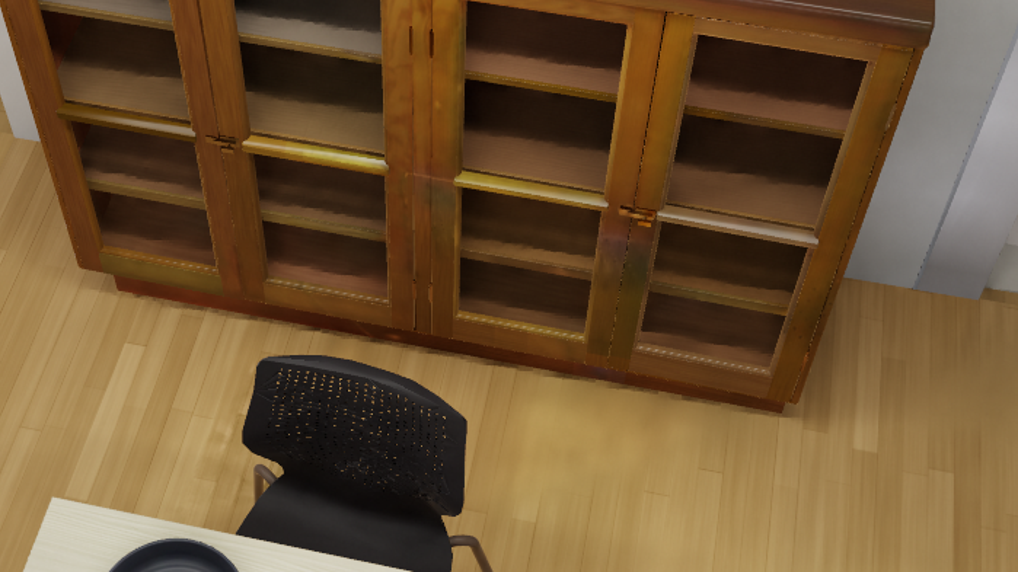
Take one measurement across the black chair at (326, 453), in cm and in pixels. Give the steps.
Physical size ≈ 45.3 cm
Endpoints: (241, 436), (464, 483)
Size in pixels = sqrt((464 - 241)^2 + (483 - 436)^2) = 228 px
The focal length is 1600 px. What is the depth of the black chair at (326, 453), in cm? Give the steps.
Depth = focal length * physical size / size in pixels = 1600 * 45.3 / 228 = 317.9 cm
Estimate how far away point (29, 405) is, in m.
3.961
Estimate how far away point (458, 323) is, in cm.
382.1
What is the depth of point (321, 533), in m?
3.280
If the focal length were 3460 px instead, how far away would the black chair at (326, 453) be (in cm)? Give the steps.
Depth = focal length * physical size / size in pixels = 3460 * 45.3 / 228 = 687.4 cm
